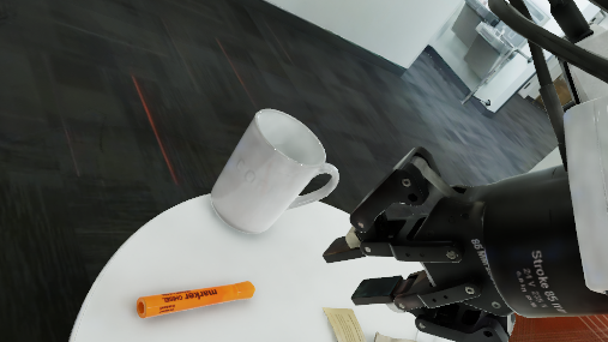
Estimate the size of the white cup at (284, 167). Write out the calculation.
Actual span ~ 14.2 cm
Edges: (246, 232), (308, 128)
Span in pixels = sqrt((308 - 246)**2 + (232 - 128)**2) = 121 px
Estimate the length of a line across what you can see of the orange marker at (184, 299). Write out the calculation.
Actual span ~ 9.4 cm
Edges: (136, 308), (237, 291)
Span in pixels = sqrt((237 - 136)**2 + (308 - 291)**2) = 102 px
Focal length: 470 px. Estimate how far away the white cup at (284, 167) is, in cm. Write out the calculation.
Distance from the camera = focal length * actual span / span in pixels = 470 * 14.2 / 121 = 55.2 cm
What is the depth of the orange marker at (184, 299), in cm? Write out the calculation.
Distance from the camera = focal length * actual span / span in pixels = 470 * 9.4 / 102 = 43.3 cm
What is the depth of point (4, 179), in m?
1.270
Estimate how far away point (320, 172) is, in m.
0.546
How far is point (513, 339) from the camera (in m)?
1.208
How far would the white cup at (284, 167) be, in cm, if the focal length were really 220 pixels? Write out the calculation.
Distance from the camera = focal length * actual span / span in pixels = 220 * 14.2 / 121 = 25.8 cm
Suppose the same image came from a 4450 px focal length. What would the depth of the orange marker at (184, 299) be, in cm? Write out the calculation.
Distance from the camera = focal length * actual span / span in pixels = 4450 * 9.4 / 102 = 410.1 cm
